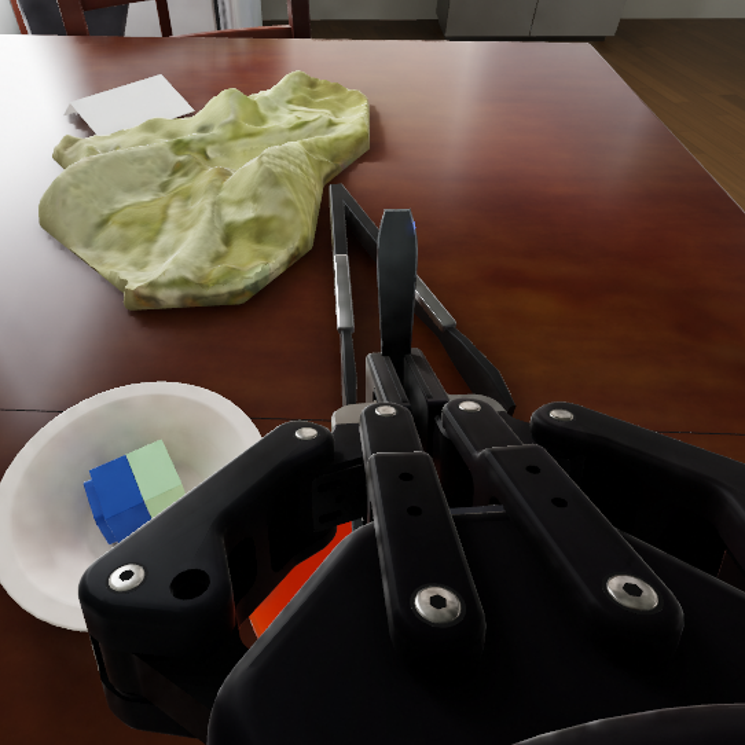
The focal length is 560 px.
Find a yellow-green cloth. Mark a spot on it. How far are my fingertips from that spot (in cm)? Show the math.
Where the fingertips would meet: at (392, 379), depth ≈ 17.1 cm
Yellow-green cloth: at (127, 212), depth ≈ 48.5 cm
Ahead = object depth − fingertip depth = 48.5 − 17.1 = 31.4 cm
Right of the fingertips ≈ -18.4 cm
Down from the fingertips ≈ -12.9 cm
Straight-line distance = √(ahead² + right² + down²) = √(31.4² + (-18.4)² + (-12.9)²) = 38.6 cm
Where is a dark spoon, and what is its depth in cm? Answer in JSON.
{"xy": [395, 323], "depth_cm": 15.8}
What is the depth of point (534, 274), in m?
0.443
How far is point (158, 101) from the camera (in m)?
0.662
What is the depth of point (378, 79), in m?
0.732
